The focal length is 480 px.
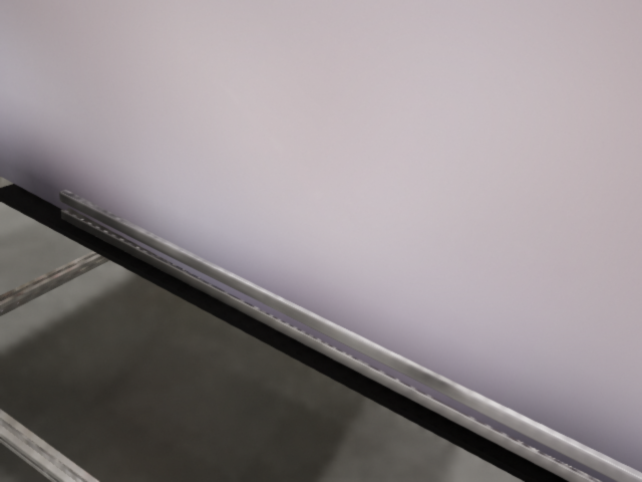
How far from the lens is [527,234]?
265 mm

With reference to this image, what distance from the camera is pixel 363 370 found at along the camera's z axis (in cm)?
35.7

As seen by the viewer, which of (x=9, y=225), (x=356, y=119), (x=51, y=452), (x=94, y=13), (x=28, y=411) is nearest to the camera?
(x=356, y=119)

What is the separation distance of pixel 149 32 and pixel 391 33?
168mm

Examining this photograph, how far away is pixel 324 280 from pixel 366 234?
0.054 metres

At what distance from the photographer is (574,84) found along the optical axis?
22.5cm

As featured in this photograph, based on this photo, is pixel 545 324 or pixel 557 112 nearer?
pixel 557 112

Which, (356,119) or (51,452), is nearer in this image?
(356,119)

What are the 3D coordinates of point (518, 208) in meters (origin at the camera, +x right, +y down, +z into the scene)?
(0.107, -0.018, 0.261)

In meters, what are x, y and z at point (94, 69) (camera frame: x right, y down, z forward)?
(-0.168, -0.127, 0.359)

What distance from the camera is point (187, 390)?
1.165 metres

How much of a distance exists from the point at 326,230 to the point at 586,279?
0.157 meters

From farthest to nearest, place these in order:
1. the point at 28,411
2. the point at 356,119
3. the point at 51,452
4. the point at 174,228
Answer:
the point at 28,411, the point at 51,452, the point at 174,228, the point at 356,119

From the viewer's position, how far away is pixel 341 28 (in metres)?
0.262

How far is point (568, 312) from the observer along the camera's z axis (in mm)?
273

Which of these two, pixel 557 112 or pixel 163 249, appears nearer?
pixel 557 112

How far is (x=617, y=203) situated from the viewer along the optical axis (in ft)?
0.783

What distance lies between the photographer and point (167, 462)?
3.278 feet

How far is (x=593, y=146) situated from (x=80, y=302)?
1.399 meters

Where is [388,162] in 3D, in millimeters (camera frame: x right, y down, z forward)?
(40, -46, 283)

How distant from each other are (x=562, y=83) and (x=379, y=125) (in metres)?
0.094

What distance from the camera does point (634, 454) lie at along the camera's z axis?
292 millimetres

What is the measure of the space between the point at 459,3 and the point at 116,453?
1.063 metres
